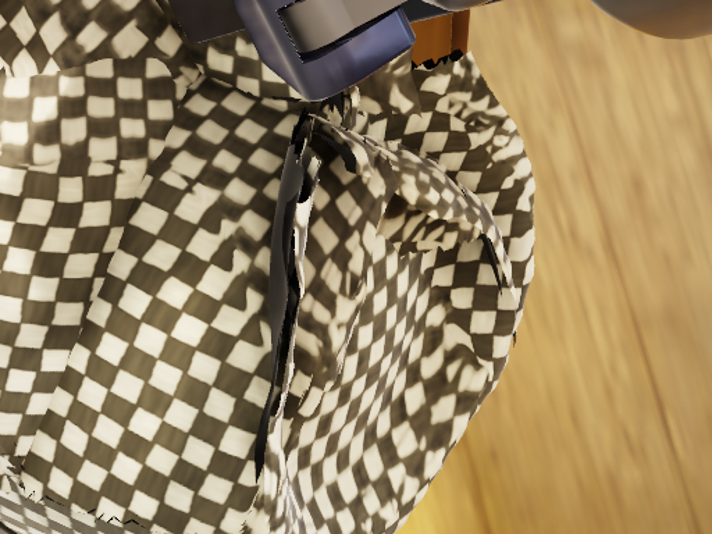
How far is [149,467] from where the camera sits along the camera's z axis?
0.595 metres

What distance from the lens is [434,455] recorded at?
0.660 metres

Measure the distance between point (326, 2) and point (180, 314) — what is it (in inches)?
4.56

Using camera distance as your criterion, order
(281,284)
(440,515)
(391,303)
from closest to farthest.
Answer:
(281,284)
(391,303)
(440,515)

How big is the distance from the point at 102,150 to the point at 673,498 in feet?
4.144

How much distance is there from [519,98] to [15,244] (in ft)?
4.649

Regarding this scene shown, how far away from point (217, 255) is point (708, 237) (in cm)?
136.3

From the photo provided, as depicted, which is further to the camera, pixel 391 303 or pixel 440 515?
pixel 440 515

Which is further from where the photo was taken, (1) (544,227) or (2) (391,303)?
(1) (544,227)

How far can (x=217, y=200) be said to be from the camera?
0.588 meters

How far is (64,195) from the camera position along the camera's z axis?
1.915ft

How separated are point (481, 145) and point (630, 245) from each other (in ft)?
4.267

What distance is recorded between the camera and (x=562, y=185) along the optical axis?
194.1cm

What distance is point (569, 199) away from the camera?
193.5 centimetres

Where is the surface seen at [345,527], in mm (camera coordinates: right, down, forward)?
(-2, 61, 638)

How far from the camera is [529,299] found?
1.890m

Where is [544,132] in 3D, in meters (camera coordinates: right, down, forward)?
(0.136, -0.097, 1.965)

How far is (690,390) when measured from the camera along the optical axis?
185.4cm

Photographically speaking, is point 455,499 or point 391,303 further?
point 455,499

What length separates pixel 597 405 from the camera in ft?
6.058

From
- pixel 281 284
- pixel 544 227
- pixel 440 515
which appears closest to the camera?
pixel 281 284

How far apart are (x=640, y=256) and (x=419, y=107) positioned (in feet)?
4.370

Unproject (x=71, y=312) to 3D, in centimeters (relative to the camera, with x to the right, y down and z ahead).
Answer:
(-6.2, 1.0, 59.5)
